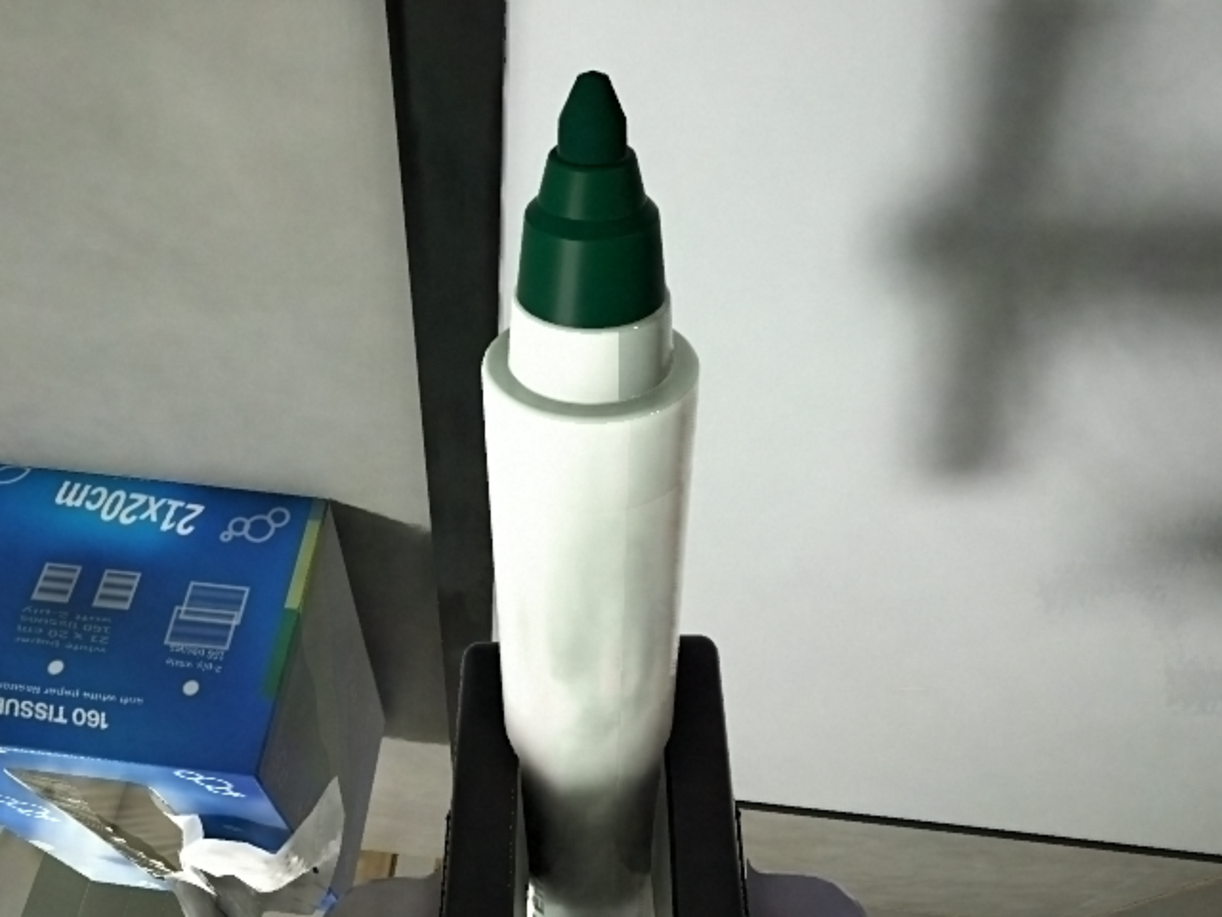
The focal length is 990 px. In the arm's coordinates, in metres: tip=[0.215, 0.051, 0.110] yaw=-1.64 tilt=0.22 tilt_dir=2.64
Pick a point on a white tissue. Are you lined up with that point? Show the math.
White tissue: at (220, 879)
Spot straight below the gripper: (632, 144)
Error right in the image ≈ -0.144 m
Error up in the image ≈ -0.305 m
Image right, in the arm's axes = (cos(yaw), sin(yaw)) = (cos(-1.64), sin(-1.64)) = (-0.069, -0.998)
Image up, in the arm's axes = (-sin(yaw), cos(yaw)) = (0.998, -0.069)
Move = error right × image right + error up × image up = -0.144 × (-0.069, -0.998) + (-0.305) × (0.998, -0.069) = (-0.294, 0.165) m
New position = tip + move = (0.215, 0.051) + (-0.294, 0.165) = (-0.079, 0.216) m
Length of the move = √((-0.294)² + 0.165²) = 0.337 m
Lined up (within 0.02 m)? 0.337 ≥ 0.02, so no
